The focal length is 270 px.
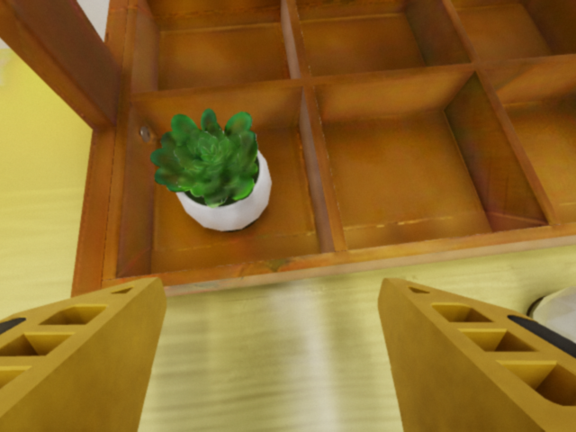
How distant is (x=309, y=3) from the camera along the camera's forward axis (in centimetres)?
25.4

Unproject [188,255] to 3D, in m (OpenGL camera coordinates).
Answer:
(-0.070, -0.027, -0.186)

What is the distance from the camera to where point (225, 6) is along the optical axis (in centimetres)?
24.6

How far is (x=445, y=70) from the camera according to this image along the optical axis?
19.6 cm

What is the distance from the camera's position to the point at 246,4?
0.809 ft

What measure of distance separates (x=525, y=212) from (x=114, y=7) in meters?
0.329

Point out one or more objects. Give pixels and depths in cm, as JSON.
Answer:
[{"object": "succulent", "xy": [215, 187], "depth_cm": 14.2}]

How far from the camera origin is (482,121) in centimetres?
19.6

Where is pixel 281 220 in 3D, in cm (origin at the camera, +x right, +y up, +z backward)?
(-0.6, -0.3, -19.7)

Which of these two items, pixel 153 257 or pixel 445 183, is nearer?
pixel 153 257

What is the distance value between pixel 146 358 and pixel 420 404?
7.7 centimetres

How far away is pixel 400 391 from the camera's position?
0.080 m

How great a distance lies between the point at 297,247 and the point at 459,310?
0.403 ft

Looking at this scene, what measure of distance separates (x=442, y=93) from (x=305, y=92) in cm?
11.3

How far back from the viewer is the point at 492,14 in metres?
0.279

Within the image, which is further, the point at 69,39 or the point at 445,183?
the point at 445,183

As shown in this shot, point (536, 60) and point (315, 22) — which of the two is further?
point (315, 22)

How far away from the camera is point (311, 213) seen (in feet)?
0.655
